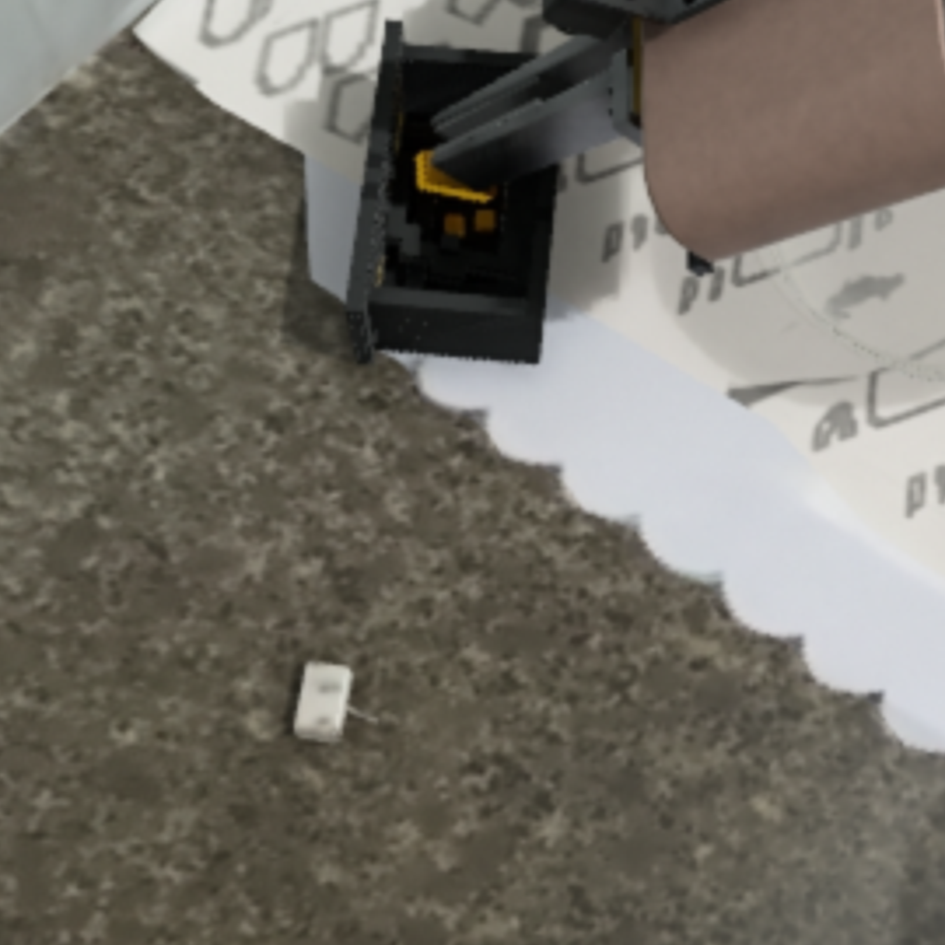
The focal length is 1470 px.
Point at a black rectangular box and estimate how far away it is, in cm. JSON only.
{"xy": [474, 267], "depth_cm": 56.5}
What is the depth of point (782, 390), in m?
0.564
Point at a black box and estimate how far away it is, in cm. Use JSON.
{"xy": [425, 68], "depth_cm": 56.7}
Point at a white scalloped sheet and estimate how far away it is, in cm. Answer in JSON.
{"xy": [785, 540], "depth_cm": 54.5}
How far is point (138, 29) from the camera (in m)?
0.611
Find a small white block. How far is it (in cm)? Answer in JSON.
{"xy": [313, 705], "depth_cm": 51.8}
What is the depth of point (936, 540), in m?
0.544
